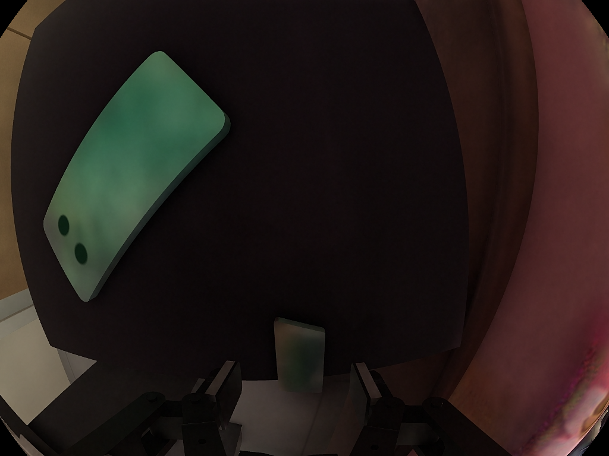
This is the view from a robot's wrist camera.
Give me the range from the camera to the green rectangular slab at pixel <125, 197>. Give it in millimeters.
Around 120 millimeters.
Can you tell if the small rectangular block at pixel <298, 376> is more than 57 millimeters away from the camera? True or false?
true
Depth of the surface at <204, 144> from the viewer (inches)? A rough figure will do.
5 inches, roughly.
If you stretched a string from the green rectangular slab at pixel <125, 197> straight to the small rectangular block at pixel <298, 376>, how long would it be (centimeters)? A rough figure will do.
Just about 16 centimeters.
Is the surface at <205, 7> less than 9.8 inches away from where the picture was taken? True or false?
true
